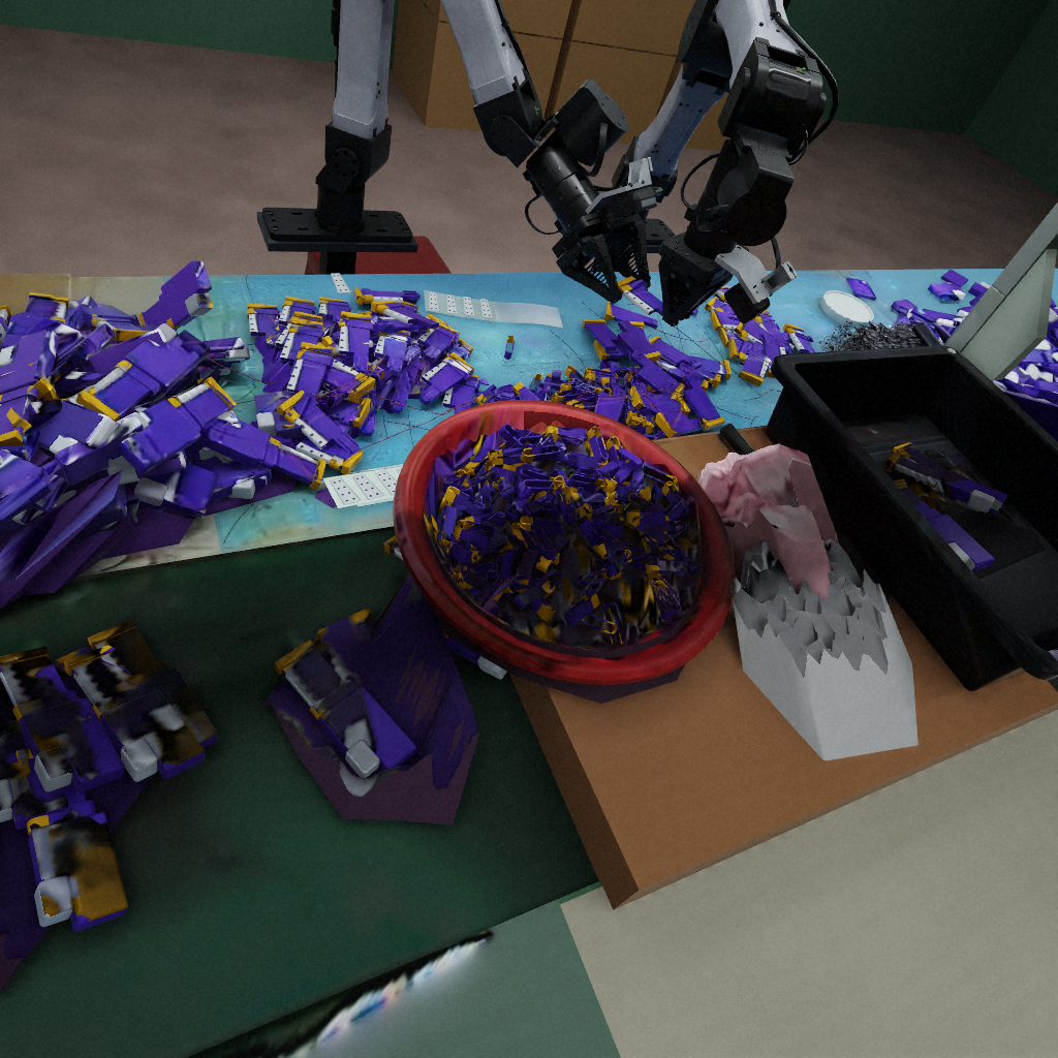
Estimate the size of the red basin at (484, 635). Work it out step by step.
Actual size ≈ 31.9 cm
Opposite edges: (404, 462), (723, 622)
Apparent size = √((723 - 404)² + (622 - 462)²) = 357 px
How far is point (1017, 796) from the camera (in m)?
0.713
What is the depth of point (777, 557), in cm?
70.3
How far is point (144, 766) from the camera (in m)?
0.514
